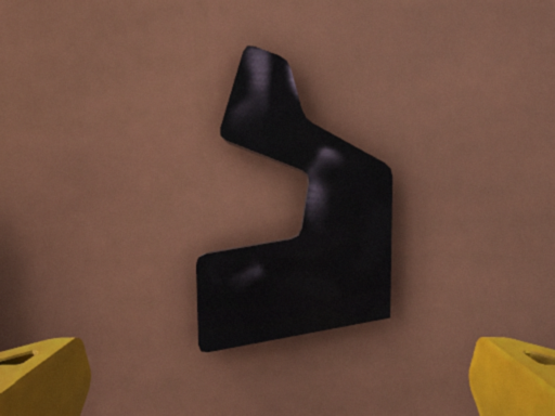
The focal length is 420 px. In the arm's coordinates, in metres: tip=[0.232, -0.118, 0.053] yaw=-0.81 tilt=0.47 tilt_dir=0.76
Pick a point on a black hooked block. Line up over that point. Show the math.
Black hooked block: pixel (334, 229)
Spot straight below the gripper: (277, 311)
Offset right in the image ~ 0.018 m
Offset up in the image ~ 0.026 m
Image right, in the arm's axes = (cos(yaw), sin(yaw)) = (cos(-0.81), sin(-0.81)) = (0.689, -0.724)
Image up, in the arm's axes = (-sin(yaw), cos(yaw)) = (0.724, 0.689)
Move = offset right * image right + offset up * image up = 0.018 * (0.689, -0.724) + 0.026 * (0.724, 0.689) = (0.031, 0.005) m
New position = tip + move = (0.232, -0.118) + (0.031, 0.005) = (0.263, -0.113) m
Length of the move = sqrt(0.031**2 + 0.005**2) = 0.031 m
Lined up before the move (within 0.02 m)? 0.031 >= 0.02, so no
